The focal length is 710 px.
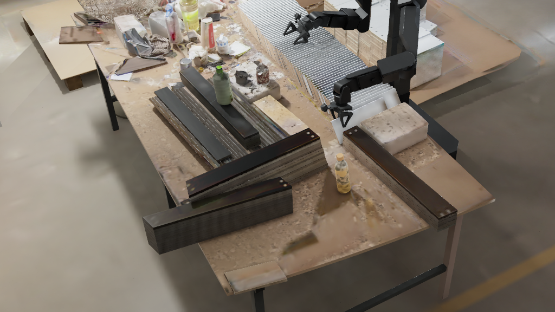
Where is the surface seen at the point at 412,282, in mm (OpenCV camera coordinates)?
(646, 607, 3417)

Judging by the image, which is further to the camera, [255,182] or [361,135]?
[361,135]

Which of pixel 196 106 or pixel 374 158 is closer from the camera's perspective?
pixel 374 158

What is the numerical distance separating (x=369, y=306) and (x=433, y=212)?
0.678 meters

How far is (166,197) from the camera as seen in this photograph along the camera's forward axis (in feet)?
12.620

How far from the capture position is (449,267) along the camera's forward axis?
11.414ft

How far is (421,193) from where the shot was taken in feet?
9.770

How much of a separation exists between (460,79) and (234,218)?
2.498 m

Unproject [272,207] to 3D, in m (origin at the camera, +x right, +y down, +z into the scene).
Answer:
(-0.021, 0.216, 2.967)

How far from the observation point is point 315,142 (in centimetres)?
310.6

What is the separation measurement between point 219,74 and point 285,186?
693mm

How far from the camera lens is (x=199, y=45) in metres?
4.035

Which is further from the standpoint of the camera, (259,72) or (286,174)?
(259,72)

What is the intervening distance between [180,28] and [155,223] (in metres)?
1.605

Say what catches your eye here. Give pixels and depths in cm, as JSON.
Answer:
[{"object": "black strip", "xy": [189, 72], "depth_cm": 362.8}, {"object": "black-topped block", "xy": [247, 195], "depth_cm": 289.1}]

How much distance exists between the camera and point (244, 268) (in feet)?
9.146

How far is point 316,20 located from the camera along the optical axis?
371.1 centimetres

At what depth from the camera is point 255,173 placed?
9.804 feet
